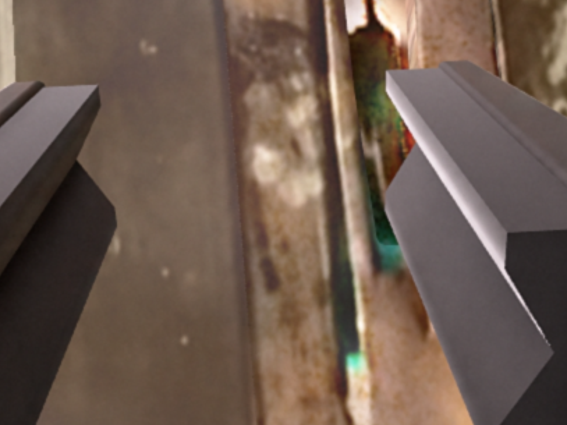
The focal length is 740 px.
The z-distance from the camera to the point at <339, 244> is 20.2 cm.
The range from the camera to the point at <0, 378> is 6.7 cm.
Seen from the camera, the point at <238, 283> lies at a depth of 20.0 cm.
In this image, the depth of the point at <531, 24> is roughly 20.7 cm.
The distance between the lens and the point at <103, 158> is 20.3 cm.
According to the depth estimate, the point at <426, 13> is 20.7 cm from the camera.
